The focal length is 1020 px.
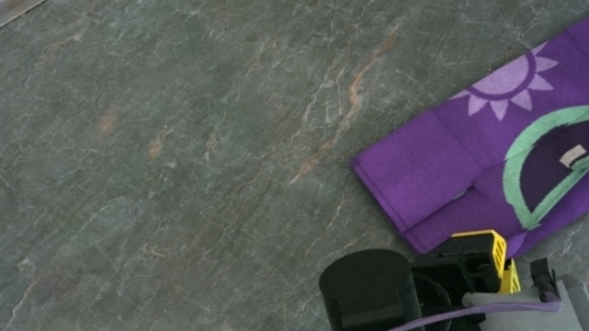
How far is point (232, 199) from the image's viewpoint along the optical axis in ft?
2.92

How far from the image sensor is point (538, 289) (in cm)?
65.2

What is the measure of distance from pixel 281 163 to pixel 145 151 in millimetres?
128

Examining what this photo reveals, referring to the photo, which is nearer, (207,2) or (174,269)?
(174,269)

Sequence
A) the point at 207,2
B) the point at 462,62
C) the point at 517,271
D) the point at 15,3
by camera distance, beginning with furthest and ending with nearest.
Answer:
the point at 15,3 > the point at 207,2 > the point at 462,62 > the point at 517,271

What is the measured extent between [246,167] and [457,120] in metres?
0.19

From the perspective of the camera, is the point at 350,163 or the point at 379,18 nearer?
the point at 350,163

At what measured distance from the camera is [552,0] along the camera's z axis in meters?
0.92

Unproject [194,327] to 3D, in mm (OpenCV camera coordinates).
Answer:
(-83, 135, 846)

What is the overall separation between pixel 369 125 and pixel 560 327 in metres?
0.29

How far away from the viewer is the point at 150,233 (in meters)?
0.89

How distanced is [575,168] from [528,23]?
165 mm

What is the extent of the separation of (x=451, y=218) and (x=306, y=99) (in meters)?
0.18

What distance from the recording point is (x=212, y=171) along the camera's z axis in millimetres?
906

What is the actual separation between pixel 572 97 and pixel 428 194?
0.490 ft

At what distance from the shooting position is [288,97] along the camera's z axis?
92.5cm

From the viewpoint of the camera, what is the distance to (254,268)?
0.86 metres

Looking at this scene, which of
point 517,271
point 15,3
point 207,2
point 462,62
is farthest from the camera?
point 15,3

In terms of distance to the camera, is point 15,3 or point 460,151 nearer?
point 460,151

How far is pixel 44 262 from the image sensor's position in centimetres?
89.6

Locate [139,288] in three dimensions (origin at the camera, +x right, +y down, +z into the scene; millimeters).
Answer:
(-133, 105, 870)

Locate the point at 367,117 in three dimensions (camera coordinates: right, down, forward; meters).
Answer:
(0.064, -0.043, 0.903)

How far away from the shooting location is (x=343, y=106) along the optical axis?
91.2 centimetres
